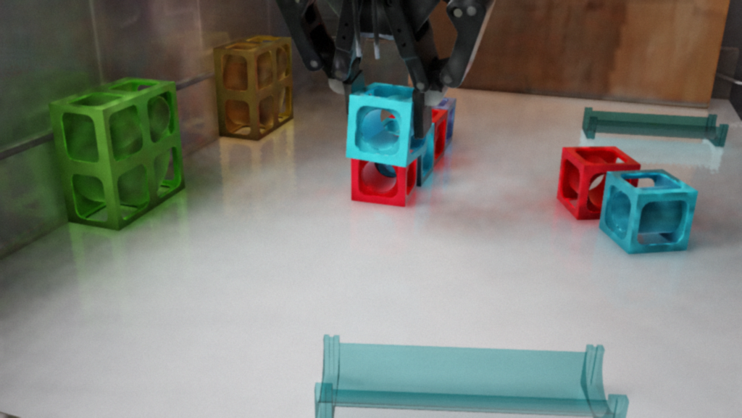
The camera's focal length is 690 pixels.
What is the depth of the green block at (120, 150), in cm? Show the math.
True size ≈ 10.8 cm
Opposite edges: (109, 82), (133, 221)
Apparent size = √((133 - 109)² + (221 - 82)²) = 141 px
Depth = focal length · true size / apparent size = 690 · 10.8 / 141 = 52.9 cm
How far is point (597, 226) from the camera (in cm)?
52.1
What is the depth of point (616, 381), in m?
0.348
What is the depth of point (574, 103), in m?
0.863
